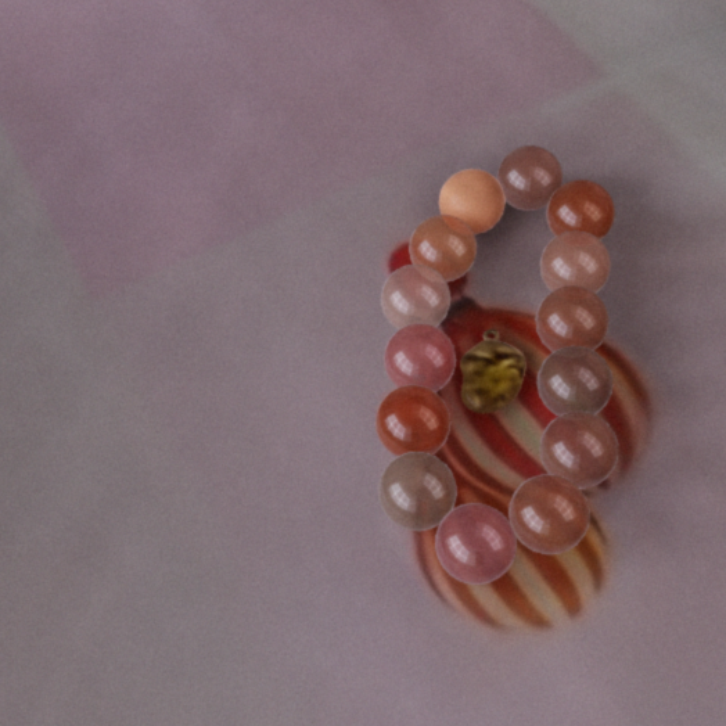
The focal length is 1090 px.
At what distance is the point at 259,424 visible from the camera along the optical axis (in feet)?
0.52

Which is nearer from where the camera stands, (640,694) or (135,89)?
(640,694)

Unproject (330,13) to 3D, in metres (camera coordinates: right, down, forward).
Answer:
(-0.006, -0.067, 0.208)

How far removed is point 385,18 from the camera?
0.21 meters

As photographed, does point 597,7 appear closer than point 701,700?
No

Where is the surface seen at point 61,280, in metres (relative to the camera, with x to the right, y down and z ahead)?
(-0.049, -0.013, 0.174)

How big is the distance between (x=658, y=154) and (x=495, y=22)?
43mm

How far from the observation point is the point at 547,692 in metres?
0.14

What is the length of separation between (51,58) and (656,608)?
0.480 ft

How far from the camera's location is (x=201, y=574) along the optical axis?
14.5 cm

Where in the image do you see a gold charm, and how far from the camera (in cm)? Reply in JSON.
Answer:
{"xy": [495, 370], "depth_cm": 15.7}

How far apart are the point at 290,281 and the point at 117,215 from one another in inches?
1.33

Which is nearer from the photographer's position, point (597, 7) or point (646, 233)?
point (646, 233)

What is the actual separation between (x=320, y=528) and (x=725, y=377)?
62mm

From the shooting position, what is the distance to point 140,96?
0.647ft

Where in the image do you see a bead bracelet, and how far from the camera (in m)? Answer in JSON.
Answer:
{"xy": [565, 385], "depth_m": 0.149}

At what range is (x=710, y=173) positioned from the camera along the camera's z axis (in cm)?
18.1

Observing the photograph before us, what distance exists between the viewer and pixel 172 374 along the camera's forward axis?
16.3 cm

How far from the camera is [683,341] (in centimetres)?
16.3
